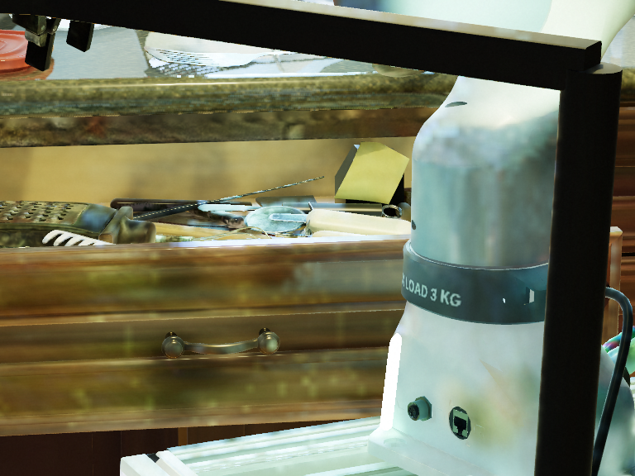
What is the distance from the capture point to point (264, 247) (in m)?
1.628

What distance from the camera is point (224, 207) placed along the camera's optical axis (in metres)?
2.080

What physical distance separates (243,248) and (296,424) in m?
0.537

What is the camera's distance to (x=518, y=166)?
1.368 meters

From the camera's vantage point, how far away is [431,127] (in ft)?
4.617

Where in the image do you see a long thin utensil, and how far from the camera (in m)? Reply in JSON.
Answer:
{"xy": [183, 208], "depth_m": 2.090}

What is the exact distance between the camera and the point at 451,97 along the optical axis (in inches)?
56.52

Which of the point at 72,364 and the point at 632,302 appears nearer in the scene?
the point at 72,364

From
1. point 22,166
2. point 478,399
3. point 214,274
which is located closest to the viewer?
point 478,399

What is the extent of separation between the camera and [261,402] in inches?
65.58

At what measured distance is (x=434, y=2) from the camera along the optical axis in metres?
1.289

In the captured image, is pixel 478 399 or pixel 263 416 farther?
pixel 263 416

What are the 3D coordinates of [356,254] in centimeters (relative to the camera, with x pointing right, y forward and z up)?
(3.2, 164.1, -1.4)

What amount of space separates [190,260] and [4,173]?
571 mm

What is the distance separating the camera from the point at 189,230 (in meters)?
2.009

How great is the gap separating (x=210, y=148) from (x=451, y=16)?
0.887m

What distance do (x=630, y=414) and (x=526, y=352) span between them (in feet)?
0.280

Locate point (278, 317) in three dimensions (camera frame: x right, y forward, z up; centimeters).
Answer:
(-3.2, 165.7, -6.6)
